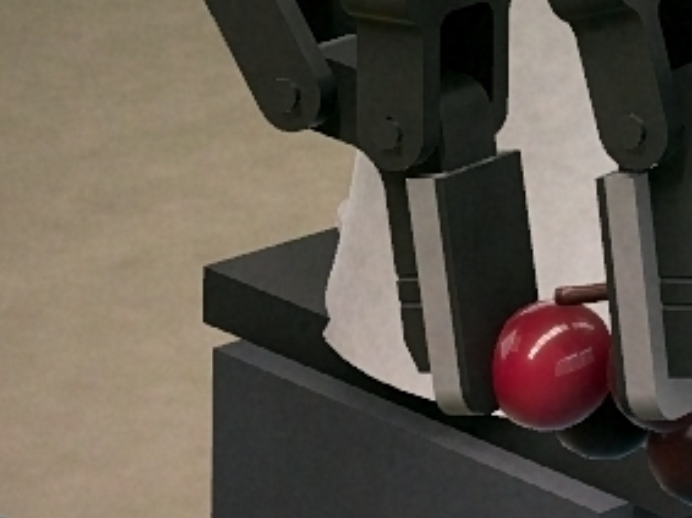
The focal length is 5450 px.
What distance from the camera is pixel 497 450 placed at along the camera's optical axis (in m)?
1.33

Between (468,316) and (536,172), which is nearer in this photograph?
(468,316)

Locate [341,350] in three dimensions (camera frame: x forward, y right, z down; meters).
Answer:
(1.354, -0.001, 0.023)

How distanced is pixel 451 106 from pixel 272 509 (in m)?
0.57

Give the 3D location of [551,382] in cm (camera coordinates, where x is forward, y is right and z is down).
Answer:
(82.2, 3.1, 1.9)

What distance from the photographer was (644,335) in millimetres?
802

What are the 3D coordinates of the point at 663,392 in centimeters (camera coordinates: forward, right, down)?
(80.5, 4.7, 2.0)

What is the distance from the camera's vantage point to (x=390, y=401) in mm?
1355

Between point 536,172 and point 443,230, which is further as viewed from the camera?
point 536,172

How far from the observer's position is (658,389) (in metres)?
0.80

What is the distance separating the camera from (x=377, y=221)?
1.34 meters

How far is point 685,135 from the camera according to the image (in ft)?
2.61

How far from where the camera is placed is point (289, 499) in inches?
54.24

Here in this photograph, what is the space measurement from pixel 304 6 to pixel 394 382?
1.617 feet

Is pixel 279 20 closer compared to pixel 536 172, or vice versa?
pixel 279 20

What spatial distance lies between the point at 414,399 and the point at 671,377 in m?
0.54

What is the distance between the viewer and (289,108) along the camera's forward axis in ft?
2.71

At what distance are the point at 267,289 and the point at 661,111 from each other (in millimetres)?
597

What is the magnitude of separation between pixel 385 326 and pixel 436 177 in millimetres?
521

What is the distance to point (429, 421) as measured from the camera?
52.88 inches

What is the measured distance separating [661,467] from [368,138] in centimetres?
6.7
